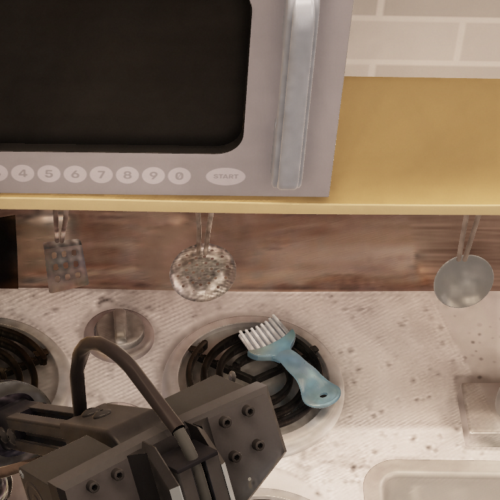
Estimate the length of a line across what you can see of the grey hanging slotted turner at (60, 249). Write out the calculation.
Actual size ≈ 2.8 cm
Endpoints: (44, 253), (81, 246)
Size in pixels = √((81 - 44)² + (253 - 246)²) = 38 px
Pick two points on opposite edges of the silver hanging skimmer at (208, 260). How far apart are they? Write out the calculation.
Actual size ≈ 4.4 cm
Endpoints: (184, 249), (236, 273)
Size in pixels = √((236 - 184)² + (273 - 249)²) = 57 px
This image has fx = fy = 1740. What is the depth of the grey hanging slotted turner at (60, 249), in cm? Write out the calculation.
Depth = focal length × actual size / size in pixels = 1740 × 2.8 / 38 = 128.2 cm
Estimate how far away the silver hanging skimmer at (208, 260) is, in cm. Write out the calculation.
Depth = focal length × actual size / size in pixels = 1740 × 4.4 / 57 = 134.3 cm
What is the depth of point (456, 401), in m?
1.308
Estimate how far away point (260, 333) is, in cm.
130.9
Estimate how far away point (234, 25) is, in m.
1.012
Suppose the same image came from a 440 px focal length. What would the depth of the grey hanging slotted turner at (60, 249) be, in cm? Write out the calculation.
Depth = focal length × actual size / size in pixels = 440 × 2.8 / 38 = 32.4 cm
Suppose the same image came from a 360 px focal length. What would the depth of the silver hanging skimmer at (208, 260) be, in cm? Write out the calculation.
Depth = focal length × actual size / size in pixels = 360 × 4.4 / 57 = 27.8 cm
